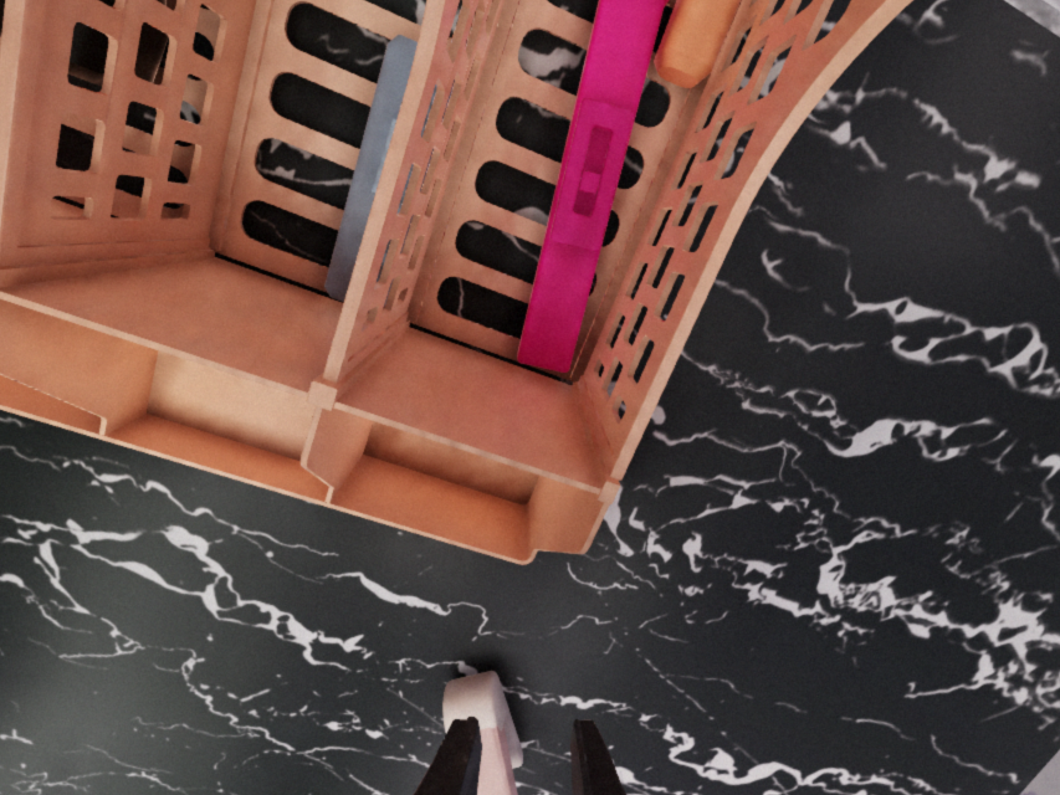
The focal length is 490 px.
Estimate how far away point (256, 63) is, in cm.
17.4
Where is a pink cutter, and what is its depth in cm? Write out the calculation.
Position in the image: (609, 63)
Edges: (565, 142), (624, 157)
Size in the image = √((624 − 565)² + (157 − 142)²) = 61 px
Real size ≈ 2.2 cm
Distance = focal length × real size / size in the image = 490 × 2.2 / 61 = 17.7 cm
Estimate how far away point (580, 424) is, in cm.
17.7
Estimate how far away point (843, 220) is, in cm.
20.6
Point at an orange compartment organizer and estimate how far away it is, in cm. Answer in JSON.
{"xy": [108, 327], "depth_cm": 11.6}
